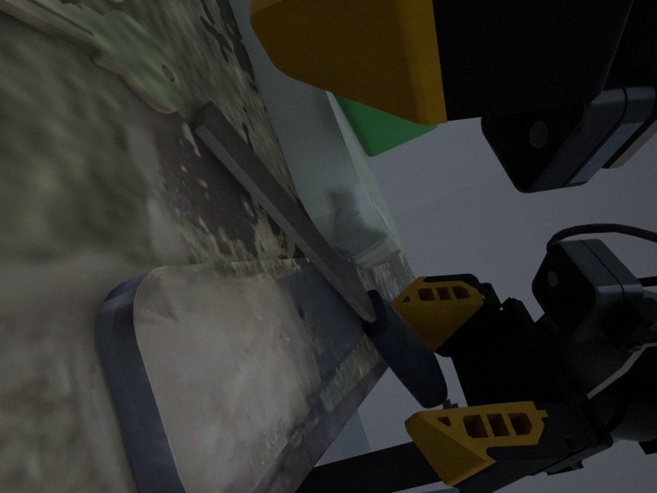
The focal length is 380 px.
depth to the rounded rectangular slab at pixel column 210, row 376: 7 cm
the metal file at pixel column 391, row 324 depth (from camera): 18 cm
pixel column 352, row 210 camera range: 20 cm
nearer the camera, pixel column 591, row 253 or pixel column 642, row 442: Pixel column 591, row 253
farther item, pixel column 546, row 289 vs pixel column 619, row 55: Pixel column 546, row 289
